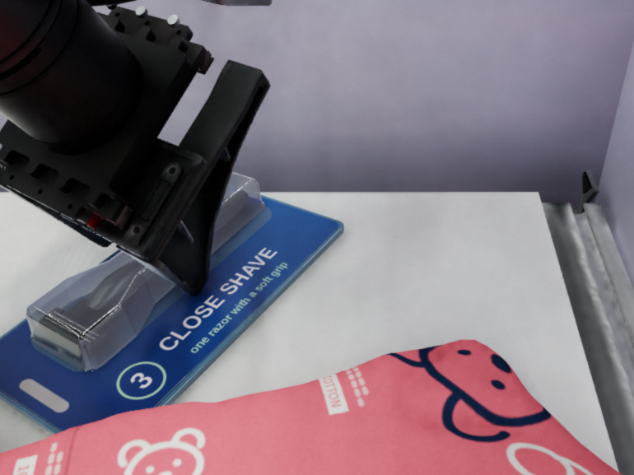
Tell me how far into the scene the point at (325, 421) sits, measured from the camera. approx. 25.0 centimeters
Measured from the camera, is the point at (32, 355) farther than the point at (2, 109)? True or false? true
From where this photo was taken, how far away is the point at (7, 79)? approx. 24.3 centimeters
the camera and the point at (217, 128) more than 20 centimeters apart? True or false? true
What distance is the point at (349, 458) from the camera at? approx. 23.6 centimeters
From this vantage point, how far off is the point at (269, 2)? approx. 33.4 centimeters
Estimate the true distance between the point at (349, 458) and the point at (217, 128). approx. 15.3 centimeters
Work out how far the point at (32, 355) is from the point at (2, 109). approx. 13.2 centimeters
